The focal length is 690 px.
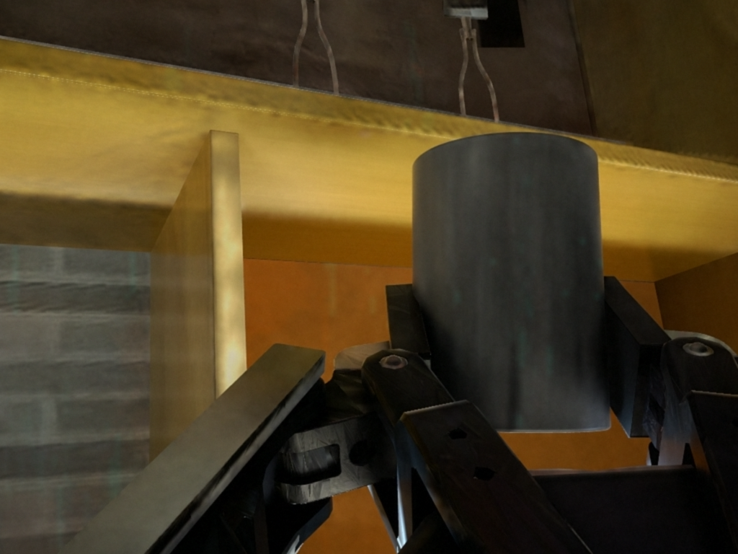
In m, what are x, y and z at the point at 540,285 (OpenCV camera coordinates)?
(0.034, 0.002, 0.139)

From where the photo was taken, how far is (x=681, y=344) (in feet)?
0.412

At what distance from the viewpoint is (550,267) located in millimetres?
140

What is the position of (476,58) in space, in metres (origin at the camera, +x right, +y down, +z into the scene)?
(0.060, -0.123, 0.390)

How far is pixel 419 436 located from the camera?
9.5 centimetres

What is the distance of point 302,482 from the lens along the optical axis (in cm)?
11.9

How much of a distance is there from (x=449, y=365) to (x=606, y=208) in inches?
7.50

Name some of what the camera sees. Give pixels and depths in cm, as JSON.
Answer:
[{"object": "grey cylinder", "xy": [526, 259], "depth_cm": 14.0}]

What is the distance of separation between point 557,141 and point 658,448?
64 mm

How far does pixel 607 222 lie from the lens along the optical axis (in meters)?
0.323

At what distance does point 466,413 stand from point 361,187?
170 millimetres

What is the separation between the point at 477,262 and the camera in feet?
0.465

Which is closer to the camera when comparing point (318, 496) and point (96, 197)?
point (318, 496)

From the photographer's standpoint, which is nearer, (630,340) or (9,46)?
(630,340)

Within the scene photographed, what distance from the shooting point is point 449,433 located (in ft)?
0.314

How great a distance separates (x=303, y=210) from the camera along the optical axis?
277mm

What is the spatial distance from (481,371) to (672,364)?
36mm

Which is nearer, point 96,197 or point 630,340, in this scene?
point 630,340
